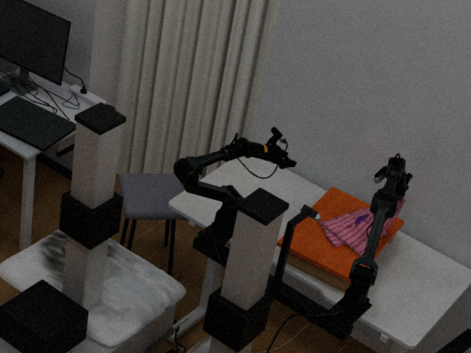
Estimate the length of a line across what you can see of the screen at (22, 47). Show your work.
Real size ~ 46.7 cm
Opposite edges: (15, 93), (29, 2)
Apparent size = sqrt((29 - 15)**2 + (93 - 2)**2) = 92 px
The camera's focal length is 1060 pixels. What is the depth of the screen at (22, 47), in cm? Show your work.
Distance = focal length * real size / apparent size = 1060 * 46.7 / 92 = 538.1 cm
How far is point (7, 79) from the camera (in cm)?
529.1
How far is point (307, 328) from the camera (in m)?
5.18
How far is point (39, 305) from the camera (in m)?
4.17
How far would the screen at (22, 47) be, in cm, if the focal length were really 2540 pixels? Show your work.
Distance = focal length * real size / apparent size = 2540 * 46.7 / 92 = 1289.3 cm
